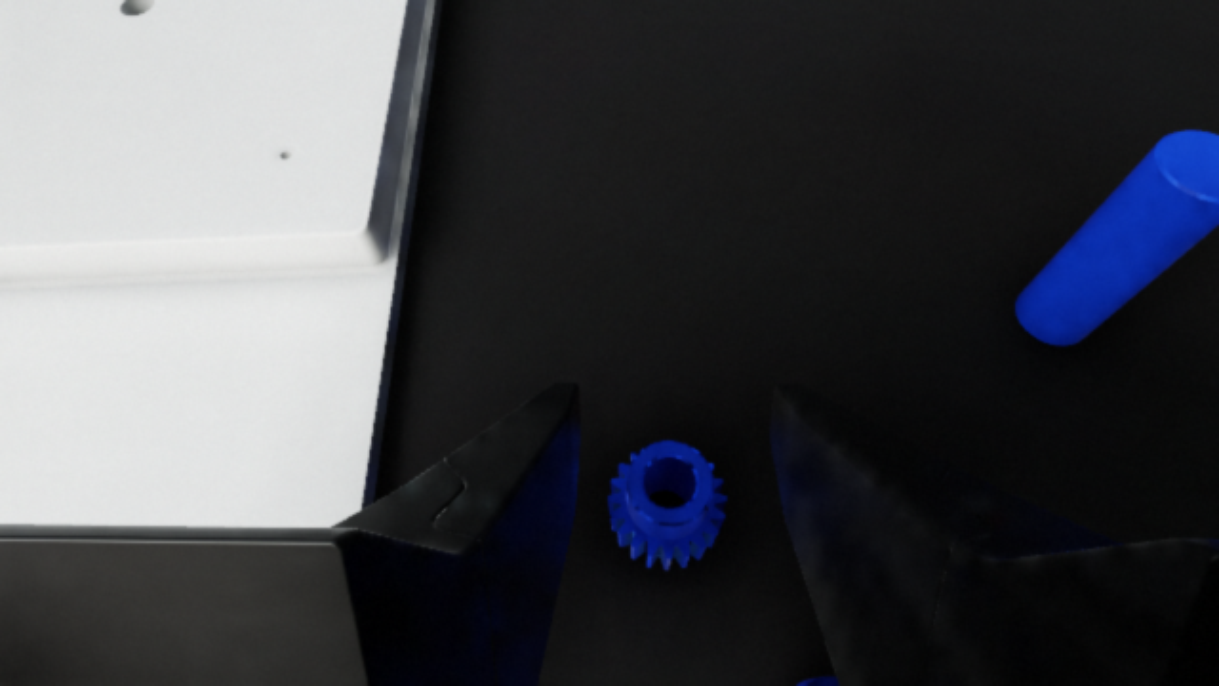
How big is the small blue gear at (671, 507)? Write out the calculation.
Physical span ≈ 2.2 cm
Opposite edges: (612, 478), (718, 531)
Span in pixels = √((718 - 612)² + (531 - 478)²) = 119 px
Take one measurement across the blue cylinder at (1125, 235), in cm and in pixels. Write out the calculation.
Physical span ≈ 1.6 cm
Opposite edges: (1096, 209), (1163, 270)
Span in pixels = √((1163 - 1096)² + (270 - 209)²) = 91 px
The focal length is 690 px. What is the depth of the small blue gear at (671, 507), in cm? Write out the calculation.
Distance = focal length × physical span / span in pixels = 690 × 2.2 / 119 = 12.8 cm
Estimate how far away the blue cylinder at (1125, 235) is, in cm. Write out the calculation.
Distance = focal length × physical span / span in pixels = 690 × 1.6 / 91 = 12.1 cm
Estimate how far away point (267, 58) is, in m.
0.177
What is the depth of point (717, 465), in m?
0.142
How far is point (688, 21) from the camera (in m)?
0.210
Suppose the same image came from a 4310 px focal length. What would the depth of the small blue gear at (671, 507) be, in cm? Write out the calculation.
Distance = focal length × physical span / span in pixels = 4310 × 2.2 / 119 = 79.7 cm
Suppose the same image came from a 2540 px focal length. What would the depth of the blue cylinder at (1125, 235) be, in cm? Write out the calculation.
Distance = focal length × physical span / span in pixels = 2540 × 1.6 / 91 = 44.7 cm
